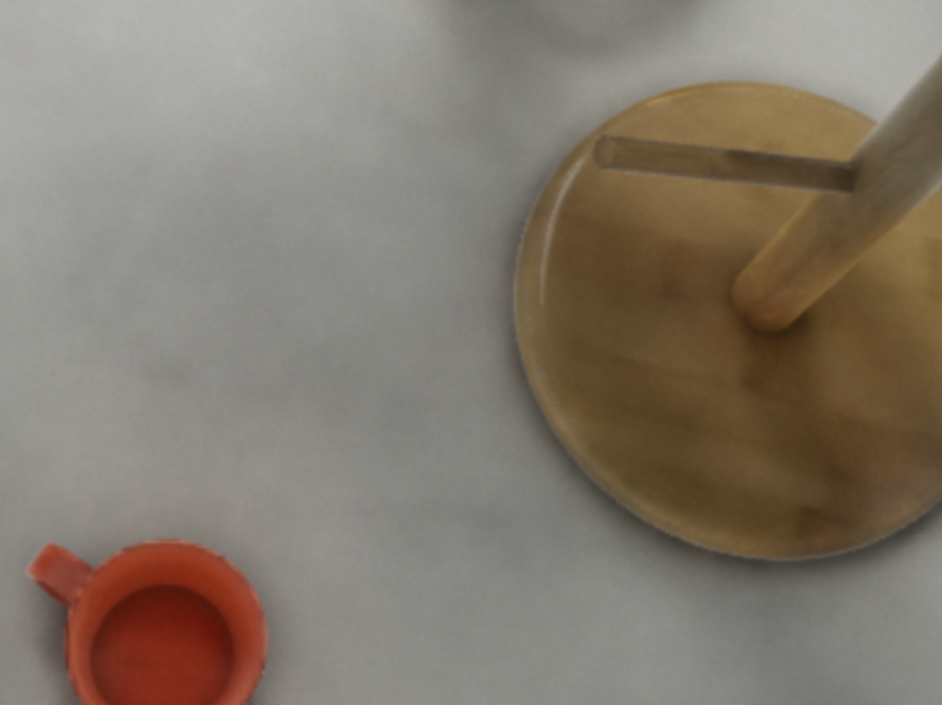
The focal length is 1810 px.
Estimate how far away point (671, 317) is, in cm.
59.4
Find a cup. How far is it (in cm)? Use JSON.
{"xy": [174, 642], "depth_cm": 55.6}
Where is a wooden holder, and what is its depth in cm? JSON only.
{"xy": [813, 343], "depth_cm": 59.4}
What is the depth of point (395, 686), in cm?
55.8
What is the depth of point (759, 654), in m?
0.57
